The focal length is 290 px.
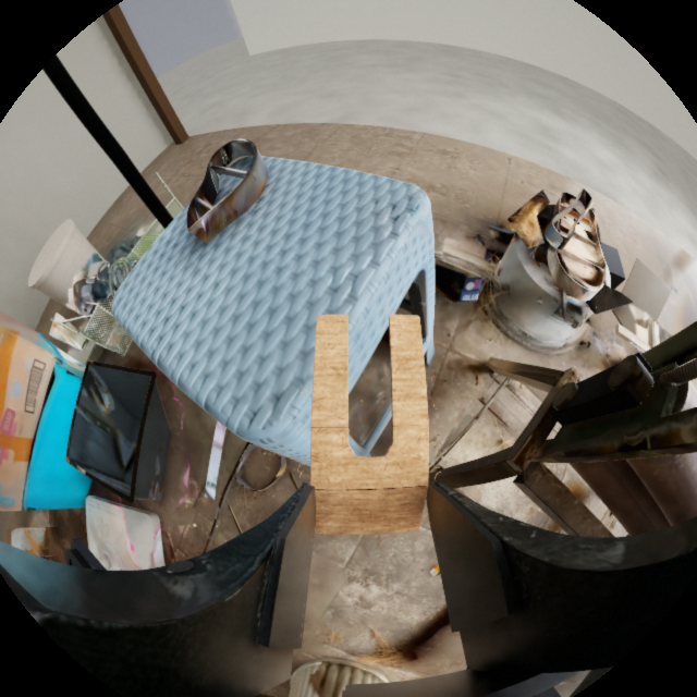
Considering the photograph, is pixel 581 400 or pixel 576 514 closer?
pixel 581 400

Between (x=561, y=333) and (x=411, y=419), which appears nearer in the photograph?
(x=411, y=419)

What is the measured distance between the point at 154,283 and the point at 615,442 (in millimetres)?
437

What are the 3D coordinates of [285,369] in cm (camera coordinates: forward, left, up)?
(18.6, 4.2, -1.4)

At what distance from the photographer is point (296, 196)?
0.254m

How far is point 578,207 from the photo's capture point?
1.493 feet

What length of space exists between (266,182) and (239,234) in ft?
0.253

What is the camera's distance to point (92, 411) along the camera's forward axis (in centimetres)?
57.9

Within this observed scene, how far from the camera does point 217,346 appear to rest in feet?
0.662

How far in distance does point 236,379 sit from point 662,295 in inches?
37.41

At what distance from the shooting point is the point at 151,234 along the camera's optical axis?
0.758 meters

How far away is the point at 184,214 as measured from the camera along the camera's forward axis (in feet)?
0.905

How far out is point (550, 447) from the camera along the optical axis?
0.245 metres

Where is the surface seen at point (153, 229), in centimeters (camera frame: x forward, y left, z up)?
(75.4, 66.4, 40.5)

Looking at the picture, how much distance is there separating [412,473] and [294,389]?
9.7cm

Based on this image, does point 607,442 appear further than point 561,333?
No

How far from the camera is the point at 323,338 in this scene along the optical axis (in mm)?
131

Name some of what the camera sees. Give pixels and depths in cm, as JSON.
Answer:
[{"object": "black tub", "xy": [132, 423], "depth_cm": 68.7}]
